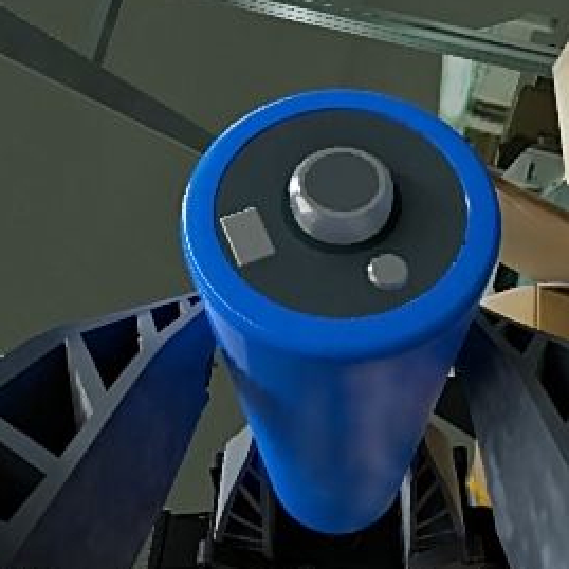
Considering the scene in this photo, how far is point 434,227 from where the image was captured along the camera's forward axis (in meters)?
0.076

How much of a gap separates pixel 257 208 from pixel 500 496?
4.9 centimetres

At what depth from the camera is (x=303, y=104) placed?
3.37 inches

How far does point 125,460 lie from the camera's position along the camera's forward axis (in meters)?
0.075

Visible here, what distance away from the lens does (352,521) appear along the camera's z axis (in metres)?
0.170

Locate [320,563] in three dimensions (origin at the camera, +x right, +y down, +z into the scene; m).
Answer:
(0.014, 0.099, 0.243)

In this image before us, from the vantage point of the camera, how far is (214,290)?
0.241 feet

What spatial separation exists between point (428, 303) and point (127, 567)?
4.6cm

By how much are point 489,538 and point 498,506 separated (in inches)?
7.00

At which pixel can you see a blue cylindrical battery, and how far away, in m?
(295, 229), 0.077 m

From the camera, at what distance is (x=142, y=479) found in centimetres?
8.1

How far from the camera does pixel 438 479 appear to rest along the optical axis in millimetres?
190

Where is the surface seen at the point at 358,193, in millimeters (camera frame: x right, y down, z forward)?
(9, -11, 73)

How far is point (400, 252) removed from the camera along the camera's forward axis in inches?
2.93
